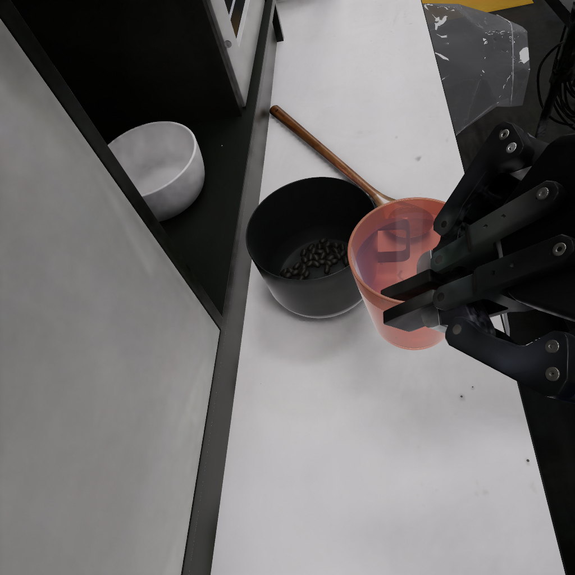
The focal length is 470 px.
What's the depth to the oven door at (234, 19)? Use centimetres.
57.7 centimetres
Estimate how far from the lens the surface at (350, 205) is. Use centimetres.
48.3 centimetres
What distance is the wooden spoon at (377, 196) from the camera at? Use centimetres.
54.2 centimetres
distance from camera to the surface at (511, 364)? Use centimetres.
18.0 centimetres
